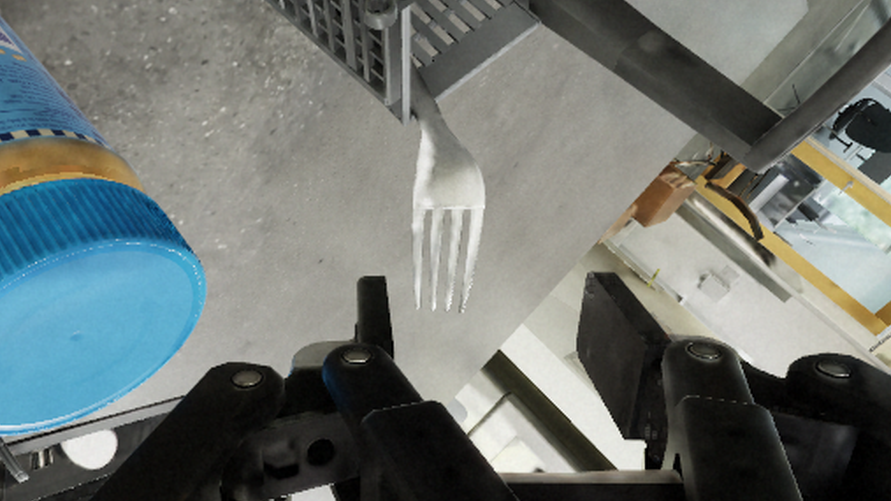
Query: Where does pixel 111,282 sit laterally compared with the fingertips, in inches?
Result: 3.5 in left
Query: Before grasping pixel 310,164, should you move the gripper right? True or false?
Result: false
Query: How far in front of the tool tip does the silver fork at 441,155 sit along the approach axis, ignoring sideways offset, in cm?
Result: 7.7 cm
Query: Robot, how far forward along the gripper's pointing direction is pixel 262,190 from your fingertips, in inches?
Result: 10.5 in
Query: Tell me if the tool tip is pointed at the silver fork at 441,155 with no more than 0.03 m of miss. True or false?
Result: true
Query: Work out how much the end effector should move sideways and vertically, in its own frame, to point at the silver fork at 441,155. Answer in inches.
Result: 0.1 in left, 0.7 in up
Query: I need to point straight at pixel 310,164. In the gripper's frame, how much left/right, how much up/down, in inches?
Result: 2.3 in left, 1.5 in down
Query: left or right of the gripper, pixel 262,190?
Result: left
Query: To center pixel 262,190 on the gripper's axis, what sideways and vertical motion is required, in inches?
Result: 3.4 in left, 2.0 in down
